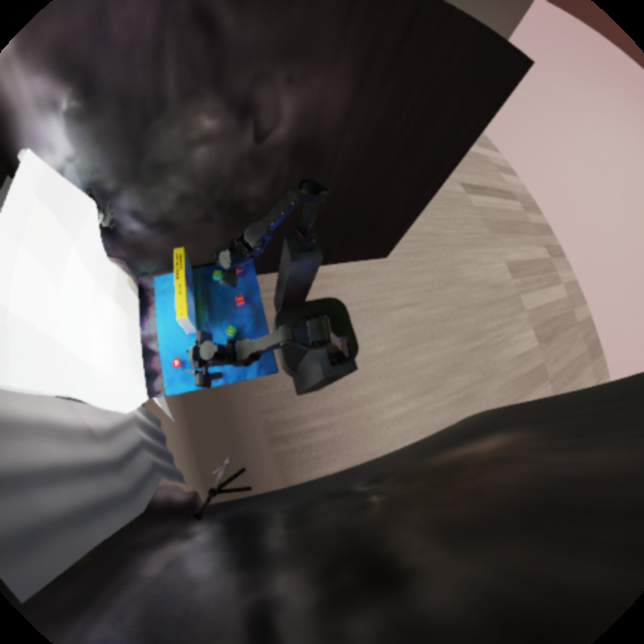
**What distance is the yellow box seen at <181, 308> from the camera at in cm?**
85.7

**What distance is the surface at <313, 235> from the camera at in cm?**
111.7

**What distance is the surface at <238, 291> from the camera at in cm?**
109.8

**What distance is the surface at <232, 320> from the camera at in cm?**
105.4

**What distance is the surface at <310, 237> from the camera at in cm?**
110.0

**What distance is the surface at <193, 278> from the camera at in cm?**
107.2

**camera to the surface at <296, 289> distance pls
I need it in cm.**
148.6

